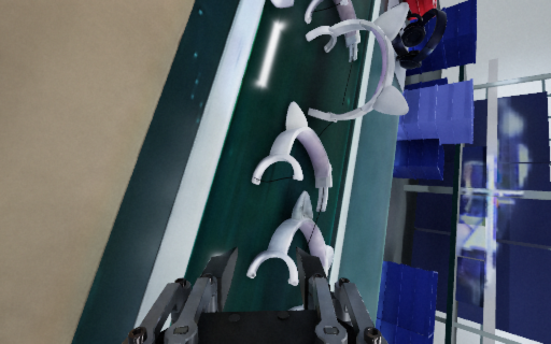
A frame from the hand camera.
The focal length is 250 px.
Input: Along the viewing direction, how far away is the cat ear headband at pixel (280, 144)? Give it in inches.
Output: The cat ear headband at pixel (280, 144) sits about 13 in away.
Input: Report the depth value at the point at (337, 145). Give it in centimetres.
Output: Its depth is about 54 cm.
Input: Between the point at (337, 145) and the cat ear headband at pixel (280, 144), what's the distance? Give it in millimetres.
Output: It's about 236 mm.
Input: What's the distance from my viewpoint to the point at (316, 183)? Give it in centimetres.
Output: It's 45 cm away.
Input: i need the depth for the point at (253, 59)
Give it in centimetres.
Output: That's 34 cm.
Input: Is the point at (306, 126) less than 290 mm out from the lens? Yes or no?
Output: No.
